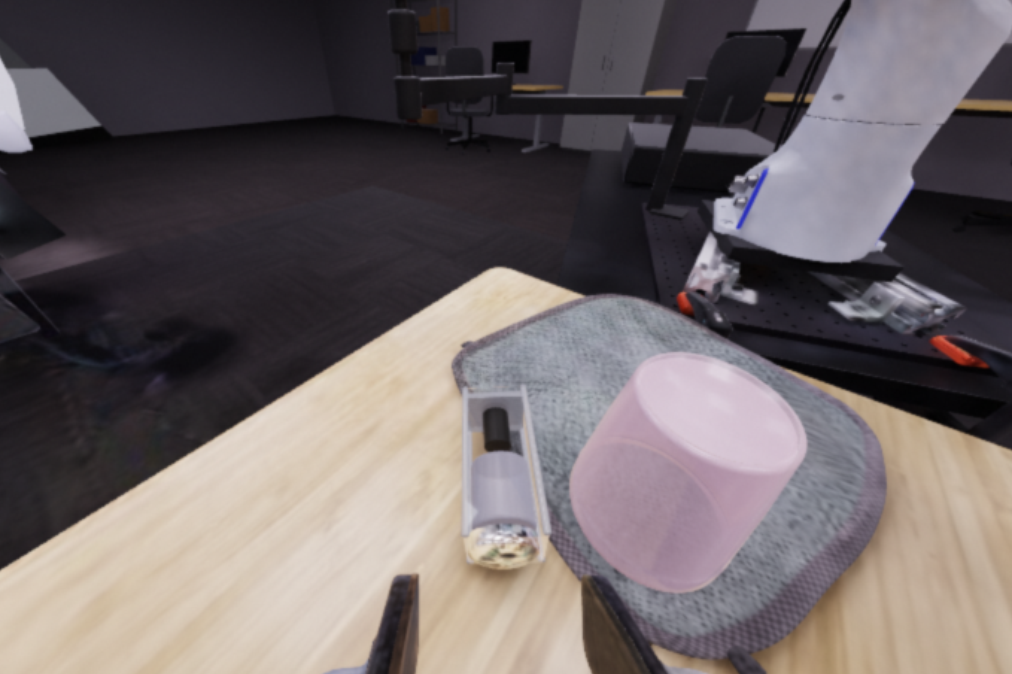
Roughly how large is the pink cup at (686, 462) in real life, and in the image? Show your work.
True size ≈ 10.1 cm
Endpoints: (614, 568), (747, 373)
Size in the image = √((747 - 614)² + (568 - 373)²) = 236 px
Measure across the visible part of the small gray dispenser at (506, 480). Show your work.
True size ≈ 7.5 cm
Endpoints: (506, 386), (506, 537)
Size in the image = 537 - 386 = 151 px
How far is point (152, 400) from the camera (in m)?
1.180
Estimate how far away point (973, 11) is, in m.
0.285
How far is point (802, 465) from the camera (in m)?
0.193
